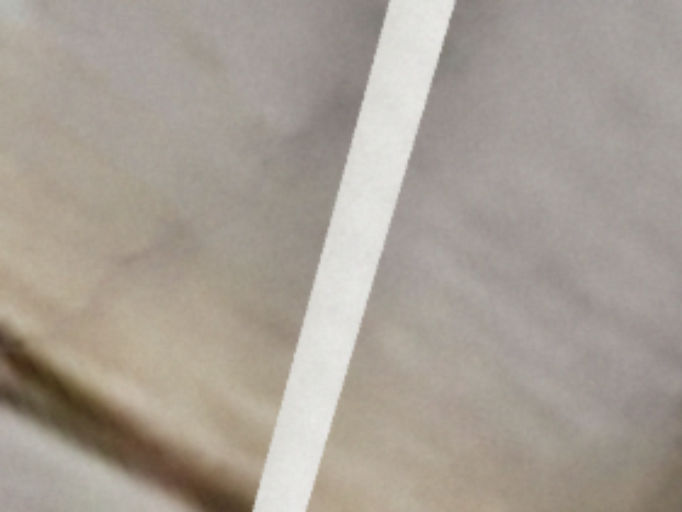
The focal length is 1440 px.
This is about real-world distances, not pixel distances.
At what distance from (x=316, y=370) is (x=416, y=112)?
0.02m

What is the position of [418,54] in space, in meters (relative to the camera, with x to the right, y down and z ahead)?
(0.005, -0.012, 0.089)

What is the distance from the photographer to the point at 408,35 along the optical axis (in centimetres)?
8.8

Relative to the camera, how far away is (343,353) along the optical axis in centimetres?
9.9

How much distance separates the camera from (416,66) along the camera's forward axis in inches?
3.50

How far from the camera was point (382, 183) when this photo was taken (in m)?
0.09

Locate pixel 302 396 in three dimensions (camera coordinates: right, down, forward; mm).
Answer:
(-3, 10, 101)

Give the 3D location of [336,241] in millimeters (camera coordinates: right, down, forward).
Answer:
(0, -1, 95)

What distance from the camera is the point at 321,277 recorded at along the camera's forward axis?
9.7cm

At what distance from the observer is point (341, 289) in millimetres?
97

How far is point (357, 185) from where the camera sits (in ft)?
0.31

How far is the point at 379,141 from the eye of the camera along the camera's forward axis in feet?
0.30

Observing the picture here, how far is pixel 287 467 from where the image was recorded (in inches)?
4.09
